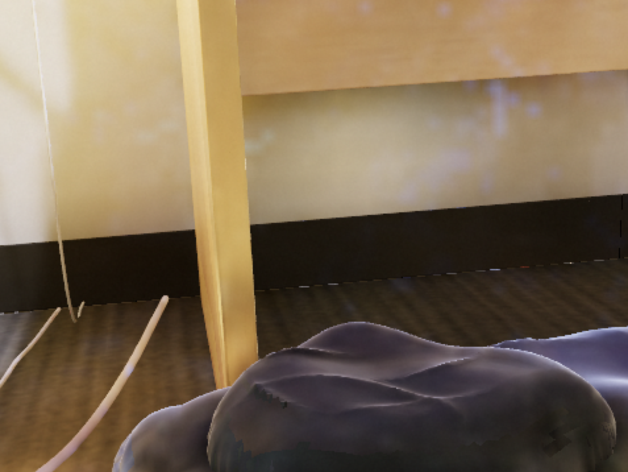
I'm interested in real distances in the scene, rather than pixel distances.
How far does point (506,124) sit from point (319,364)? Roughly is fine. Approximately 91 cm
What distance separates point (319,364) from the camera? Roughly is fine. Approximately 62 cm
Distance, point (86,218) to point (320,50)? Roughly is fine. Approximately 41 cm
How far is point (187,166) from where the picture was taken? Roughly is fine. Approximately 139 cm
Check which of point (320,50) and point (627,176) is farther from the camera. Point (627,176)
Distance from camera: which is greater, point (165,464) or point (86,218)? Point (86,218)
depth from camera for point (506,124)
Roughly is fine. Approximately 145 cm
